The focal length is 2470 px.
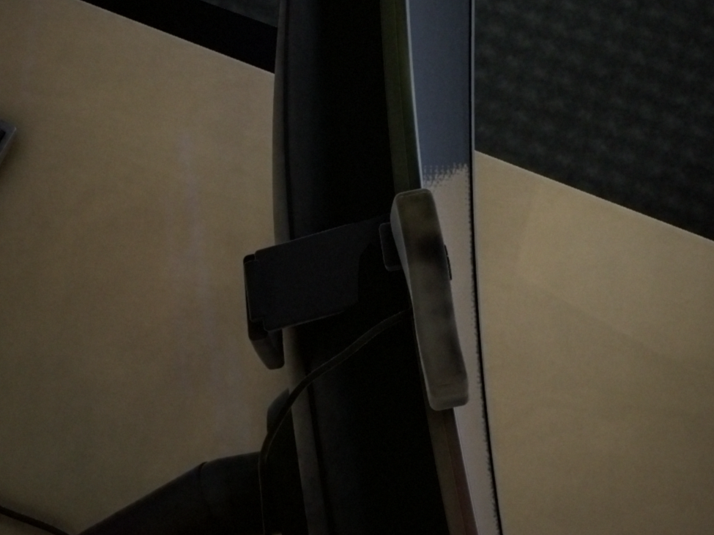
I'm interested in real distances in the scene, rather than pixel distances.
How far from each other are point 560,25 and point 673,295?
91.3 centimetres

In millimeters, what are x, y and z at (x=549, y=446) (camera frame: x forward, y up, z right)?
(1511, -110, 118)

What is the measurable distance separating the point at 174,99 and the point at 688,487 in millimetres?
407

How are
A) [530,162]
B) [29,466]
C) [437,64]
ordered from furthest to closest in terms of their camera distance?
1. [530,162]
2. [29,466]
3. [437,64]

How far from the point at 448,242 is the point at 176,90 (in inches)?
17.63

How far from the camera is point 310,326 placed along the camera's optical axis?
39.74 inches

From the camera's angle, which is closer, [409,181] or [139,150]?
[409,181]

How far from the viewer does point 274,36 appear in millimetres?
2329

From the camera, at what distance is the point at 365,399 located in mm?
964

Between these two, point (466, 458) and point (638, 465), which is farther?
point (638, 465)

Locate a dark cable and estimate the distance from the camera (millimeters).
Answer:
(43, 526), 1487 millimeters

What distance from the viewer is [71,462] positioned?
1.508 meters

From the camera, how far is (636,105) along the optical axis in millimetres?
2392

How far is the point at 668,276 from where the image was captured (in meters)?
1.544

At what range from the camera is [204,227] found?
5.096ft

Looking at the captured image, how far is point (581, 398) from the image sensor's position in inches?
59.84

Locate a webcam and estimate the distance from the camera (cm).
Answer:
[288, 291], 98.8 cm

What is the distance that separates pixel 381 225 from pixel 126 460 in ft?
1.900

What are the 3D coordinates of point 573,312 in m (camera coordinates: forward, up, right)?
(1.537, -0.028, 0.135)
